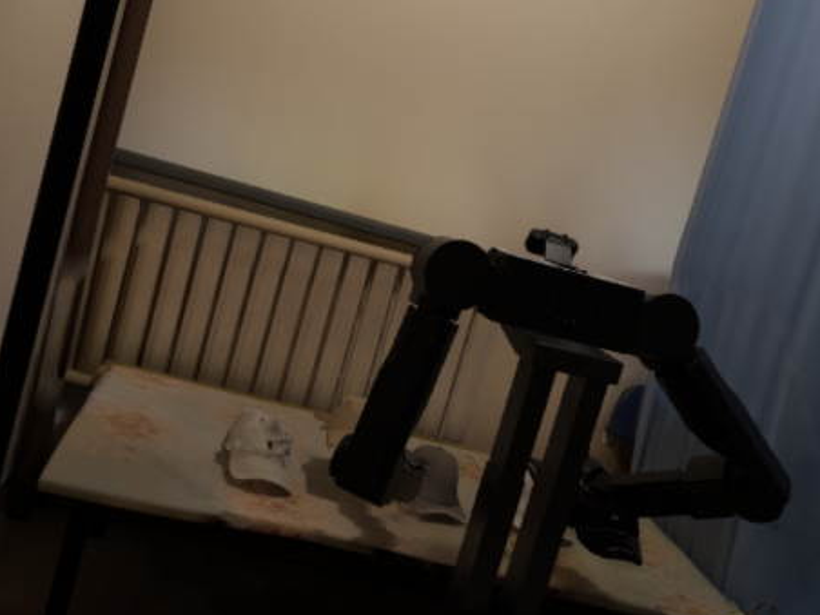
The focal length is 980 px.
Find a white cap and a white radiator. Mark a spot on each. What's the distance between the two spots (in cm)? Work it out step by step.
White cap: pixel (245, 438), depth ≈ 213.7 cm
White radiator: pixel (214, 356), depth ≈ 285.5 cm
Gap across the image ≈ 23.1 cm
Depth gap = 285.5 − 213.7 = 71.8 cm
Distance = √(gap across the image² + depth gap²) = √(23.1² + 71.8²) = 75.4 cm
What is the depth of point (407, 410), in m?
1.632
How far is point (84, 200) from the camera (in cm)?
270.3
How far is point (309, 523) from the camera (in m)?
1.979
